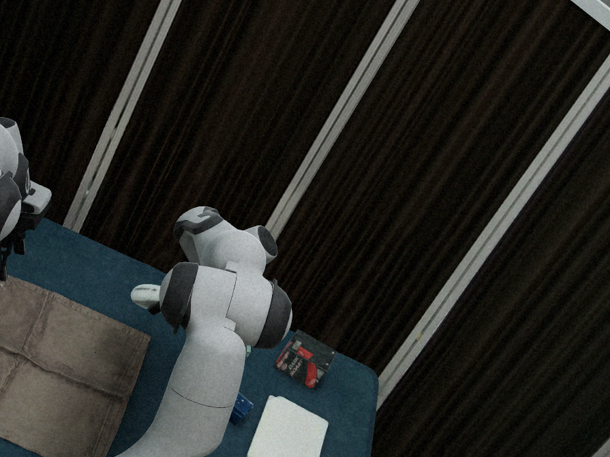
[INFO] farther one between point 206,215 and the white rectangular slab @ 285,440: white rectangular slab @ 285,440
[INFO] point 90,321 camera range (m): 2.37
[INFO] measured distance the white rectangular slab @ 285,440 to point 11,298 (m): 0.69
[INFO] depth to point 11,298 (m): 2.32
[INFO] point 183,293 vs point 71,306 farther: point 71,306
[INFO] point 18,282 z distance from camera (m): 2.36
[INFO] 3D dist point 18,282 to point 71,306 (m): 0.13
